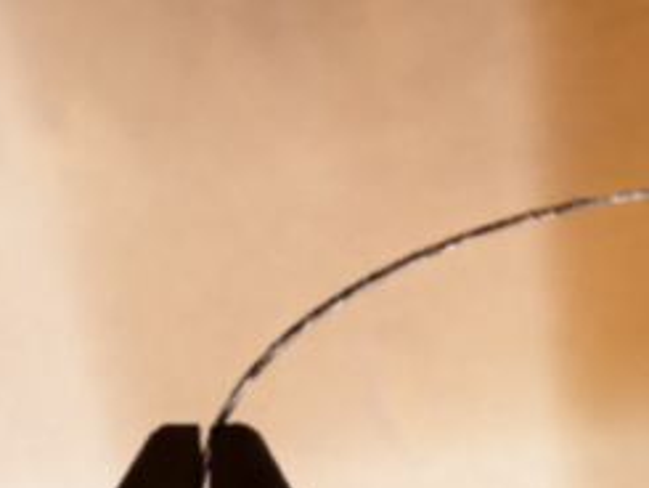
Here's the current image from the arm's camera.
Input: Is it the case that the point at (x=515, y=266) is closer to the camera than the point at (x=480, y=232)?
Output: no
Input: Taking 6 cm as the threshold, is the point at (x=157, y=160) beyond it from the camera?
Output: yes
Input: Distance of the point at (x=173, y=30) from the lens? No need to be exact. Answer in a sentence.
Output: The distance between the lens and the point at (x=173, y=30) is 12 cm.
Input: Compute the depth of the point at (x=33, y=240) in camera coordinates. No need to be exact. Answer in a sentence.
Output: The picture puts the point at (x=33, y=240) at a depth of 13 cm.
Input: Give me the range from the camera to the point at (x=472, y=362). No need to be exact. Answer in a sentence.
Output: The camera is separated from the point at (x=472, y=362) by 14 cm.
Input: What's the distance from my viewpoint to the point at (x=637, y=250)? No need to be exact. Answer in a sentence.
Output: Looking through the camera, the point at (x=637, y=250) is about 14 cm away.
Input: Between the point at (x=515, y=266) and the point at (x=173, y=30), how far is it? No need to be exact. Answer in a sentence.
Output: The point at (x=515, y=266) lies at a distance from the point at (x=173, y=30) of about 4 cm.
